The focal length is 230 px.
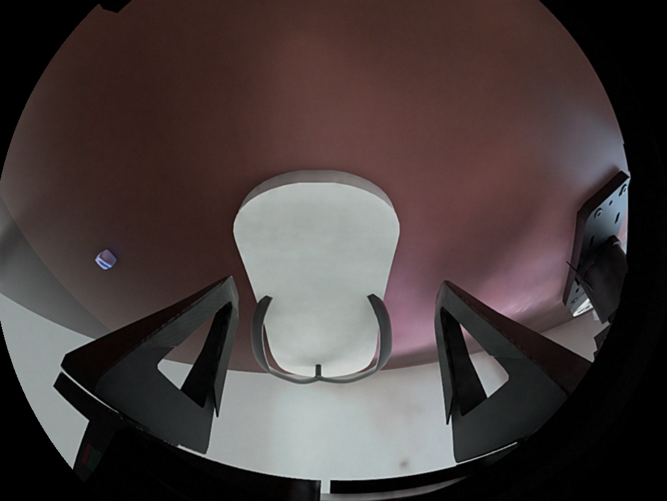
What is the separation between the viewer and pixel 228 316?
3.73 inches

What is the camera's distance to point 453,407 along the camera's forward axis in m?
0.074

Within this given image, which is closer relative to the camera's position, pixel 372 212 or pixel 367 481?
pixel 367 481

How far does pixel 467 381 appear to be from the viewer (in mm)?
75

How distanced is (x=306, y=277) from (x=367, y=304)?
1.81 inches

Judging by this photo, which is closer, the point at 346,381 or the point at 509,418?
the point at 509,418

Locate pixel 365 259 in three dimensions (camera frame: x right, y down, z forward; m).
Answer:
(0.016, 0.004, 0.115)

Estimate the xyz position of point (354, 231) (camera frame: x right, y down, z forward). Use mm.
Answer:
(9, -8, 102)

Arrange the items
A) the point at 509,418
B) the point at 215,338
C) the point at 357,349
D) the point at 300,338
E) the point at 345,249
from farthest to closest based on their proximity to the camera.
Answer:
the point at 357,349
the point at 300,338
the point at 345,249
the point at 215,338
the point at 509,418

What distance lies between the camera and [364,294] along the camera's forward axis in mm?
137

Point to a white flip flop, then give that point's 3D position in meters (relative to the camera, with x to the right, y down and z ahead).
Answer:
[288, 240], at (-0.020, -0.005, 0.104)

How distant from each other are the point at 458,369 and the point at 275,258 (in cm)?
9.8

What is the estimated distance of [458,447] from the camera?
0.061 m

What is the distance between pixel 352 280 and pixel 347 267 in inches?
0.47

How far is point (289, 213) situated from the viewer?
9.4 cm

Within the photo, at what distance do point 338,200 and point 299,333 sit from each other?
0.392ft

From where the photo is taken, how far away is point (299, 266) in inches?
4.60

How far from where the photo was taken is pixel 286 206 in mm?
92
